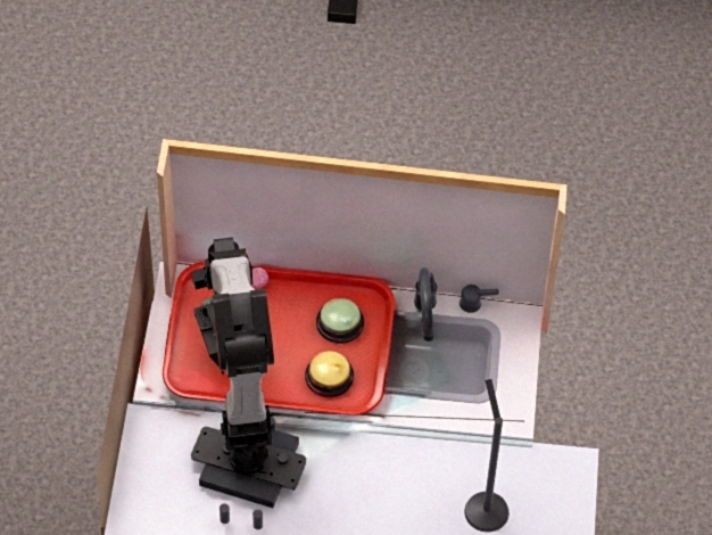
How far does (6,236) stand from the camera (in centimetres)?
551.7

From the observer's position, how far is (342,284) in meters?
4.561

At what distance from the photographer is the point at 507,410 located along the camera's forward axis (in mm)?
4423

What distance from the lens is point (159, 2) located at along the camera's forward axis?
5911 mm

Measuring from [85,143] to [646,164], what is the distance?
130.9 cm

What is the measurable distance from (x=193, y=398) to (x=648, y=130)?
68.44 inches

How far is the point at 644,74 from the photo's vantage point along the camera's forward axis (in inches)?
228.92

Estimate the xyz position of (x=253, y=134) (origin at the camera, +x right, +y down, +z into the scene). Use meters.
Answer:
(-0.241, -0.311, 5.691)

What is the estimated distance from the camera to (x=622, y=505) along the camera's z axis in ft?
16.919

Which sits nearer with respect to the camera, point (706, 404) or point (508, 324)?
point (508, 324)

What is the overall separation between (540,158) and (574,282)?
353mm

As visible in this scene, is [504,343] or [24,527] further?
[24,527]

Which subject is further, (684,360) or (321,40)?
(321,40)

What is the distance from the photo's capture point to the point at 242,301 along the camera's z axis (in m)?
4.036

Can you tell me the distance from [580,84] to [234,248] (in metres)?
1.696

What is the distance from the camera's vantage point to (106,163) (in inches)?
221.92

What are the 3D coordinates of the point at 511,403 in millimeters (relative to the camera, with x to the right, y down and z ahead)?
(283, 248, 4431)

